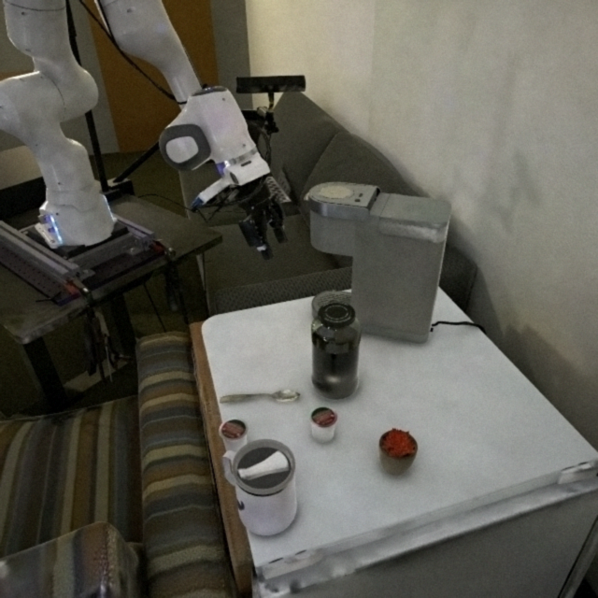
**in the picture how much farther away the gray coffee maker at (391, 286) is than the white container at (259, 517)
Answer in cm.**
30.4

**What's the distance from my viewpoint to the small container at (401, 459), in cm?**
77.1

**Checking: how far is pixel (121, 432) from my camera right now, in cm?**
119.8

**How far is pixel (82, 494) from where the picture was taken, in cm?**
105.9

